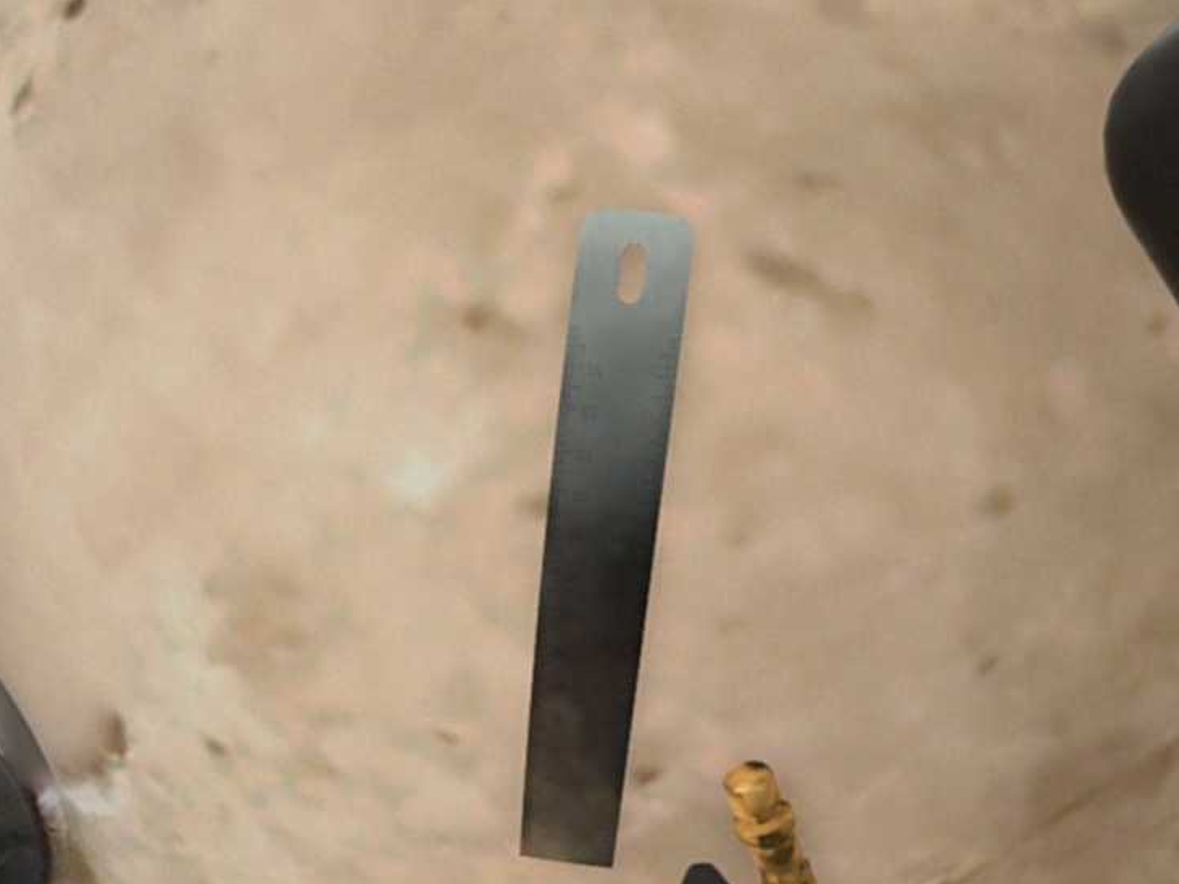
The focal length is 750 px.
(1) Edge to edge, how wide is the silver metal ruler? Tell me briefly.
Solution: I'd put it at 28 millimetres.
(2) i need the depth for the brass fitting
Tell me briefly.
Solution: 178 millimetres.
(3) Estimate how far from the lens the silver metal ruler is. Tell me briefly.
Solution: Maybe 185 millimetres.
(4) Based on this photo, what's the distance between the silver metal ruler at x=599, y=550 and the brass fitting at x=752, y=823? Tell me briefly.
Solution: Roughly 89 millimetres in a straight line.
